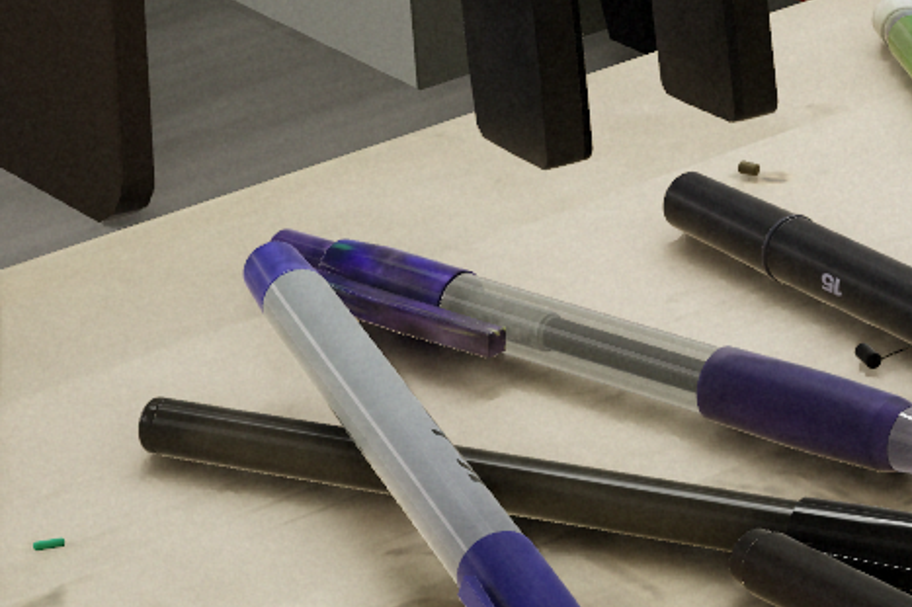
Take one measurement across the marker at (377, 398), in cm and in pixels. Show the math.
Real span ≈ 1.1 cm
Endpoints: (342, 426), (403, 380)
Apparent span = √((403 − 342)² + (426 − 380)²) = 76 px
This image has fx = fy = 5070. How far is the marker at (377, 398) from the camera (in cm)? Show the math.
Depth = focal length × real span ÷ apparent span = 5070 × 1.1 ÷ 76 = 73.4 cm
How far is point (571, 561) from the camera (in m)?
0.70
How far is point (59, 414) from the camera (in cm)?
75.8
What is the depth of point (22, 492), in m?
0.73
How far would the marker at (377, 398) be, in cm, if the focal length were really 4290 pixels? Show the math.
Depth = focal length × real span ÷ apparent span = 4290 × 1.1 ÷ 76 = 62.1 cm
